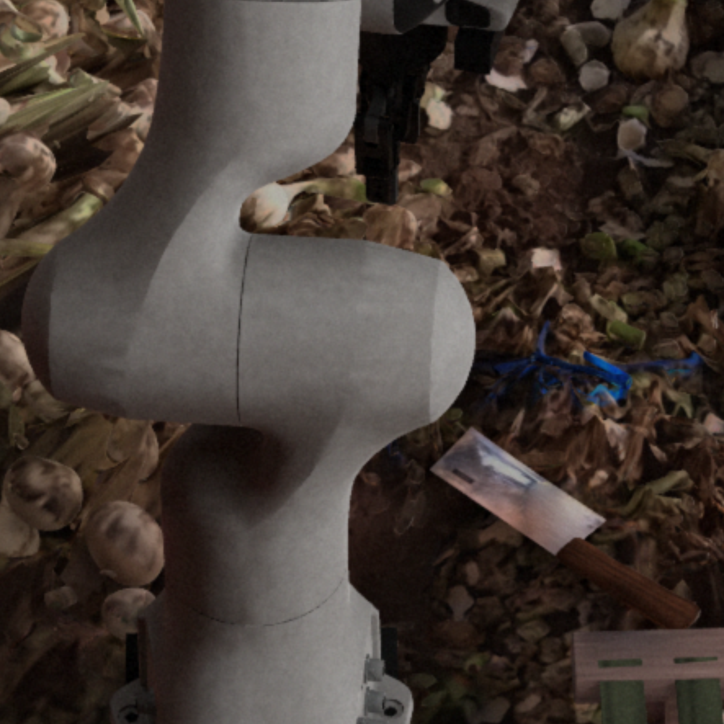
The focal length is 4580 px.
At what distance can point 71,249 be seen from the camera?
2583 mm

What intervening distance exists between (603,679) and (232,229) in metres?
0.456

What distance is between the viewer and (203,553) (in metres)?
2.673

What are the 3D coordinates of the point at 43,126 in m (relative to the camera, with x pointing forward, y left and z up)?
(3.228, 0.224, 0.165)

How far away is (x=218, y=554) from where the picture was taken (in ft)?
8.752

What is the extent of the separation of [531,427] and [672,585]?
171 mm

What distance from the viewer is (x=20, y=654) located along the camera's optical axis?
3.062 metres

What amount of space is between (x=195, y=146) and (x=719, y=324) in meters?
0.798

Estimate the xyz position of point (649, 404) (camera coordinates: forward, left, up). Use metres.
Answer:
(3.210, -0.202, -0.030)

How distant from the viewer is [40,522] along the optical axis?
120.84 inches

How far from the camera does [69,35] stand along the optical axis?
3303mm

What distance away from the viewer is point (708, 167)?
334.4cm

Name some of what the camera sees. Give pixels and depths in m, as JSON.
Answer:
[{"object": "cleaver", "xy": [486, 461], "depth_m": 3.163}]

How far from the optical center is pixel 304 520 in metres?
2.649

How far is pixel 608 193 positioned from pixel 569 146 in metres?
0.053

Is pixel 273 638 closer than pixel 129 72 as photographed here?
Yes

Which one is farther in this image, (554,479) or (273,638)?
(554,479)
